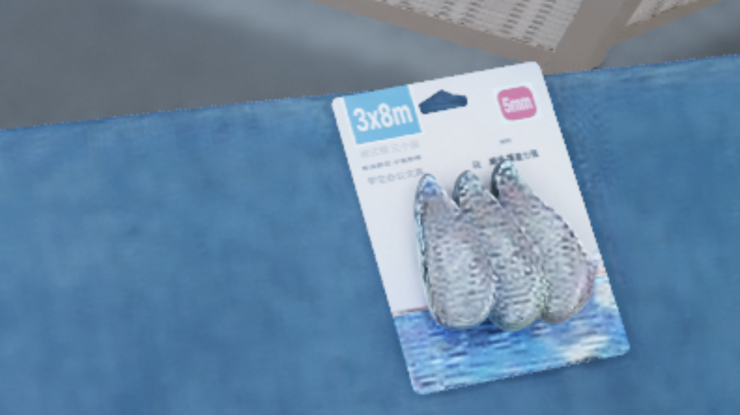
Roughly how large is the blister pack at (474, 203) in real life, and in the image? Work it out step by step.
Actual span ~ 17.1 cm
Endpoints: (438, 78), (523, 373)
Span in the image = sqrt((523 - 438)**2 + (373 - 78)**2) = 307 px
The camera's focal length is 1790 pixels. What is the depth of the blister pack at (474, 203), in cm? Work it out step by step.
Distance = focal length * actual span / span in the image = 1790 * 17.1 / 307 = 99.7 cm
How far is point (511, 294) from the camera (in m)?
0.93
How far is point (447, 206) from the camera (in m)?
0.94
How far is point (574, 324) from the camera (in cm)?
95.5
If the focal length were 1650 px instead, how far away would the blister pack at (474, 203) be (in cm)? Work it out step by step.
Distance = focal length * actual span / span in the image = 1650 * 17.1 / 307 = 91.9 cm
